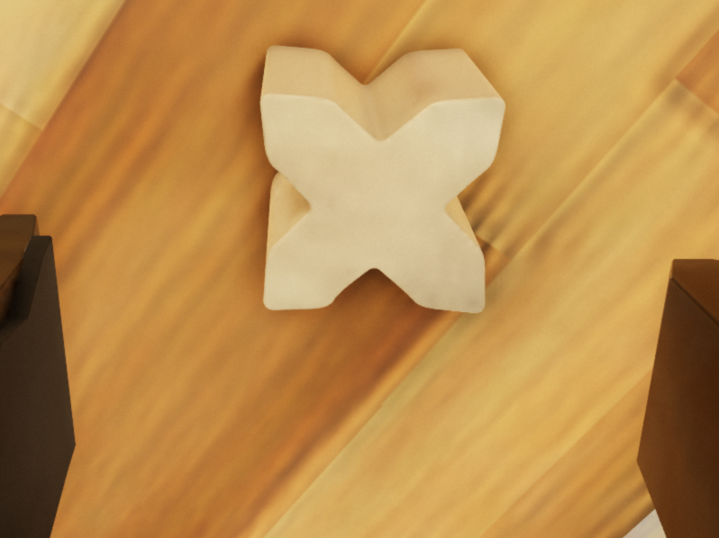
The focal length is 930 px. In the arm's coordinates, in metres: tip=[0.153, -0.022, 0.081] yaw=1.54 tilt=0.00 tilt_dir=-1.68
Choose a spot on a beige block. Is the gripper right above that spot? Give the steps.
Beige block: pixel (439, 112)
Spot straight below the gripper: (346, 259)
Error right in the image ≈ 0.010 m
Error up in the image ≈ 0.016 m
Image right, in the arm's axes = (cos(yaw), sin(yaw)) = (cos(1.54), sin(1.54)) = (0.031, 1.000)
Image up, in the arm's axes = (-sin(yaw), cos(yaw)) = (-1.000, 0.031)
Move = error right × image right + error up × image up = 0.010 × (0.031, 1.000) + 0.016 × (-1.000, 0.031) = (-0.016, 0.010) m
Target = tip + move = (0.153, -0.022) + (-0.016, 0.010) = (0.137, -0.012) m
Length of the move = √((-0.016)² + 0.010²) = 0.019 m
Lined up (within 0.02 m)? 0.019 < 0.02, so yes
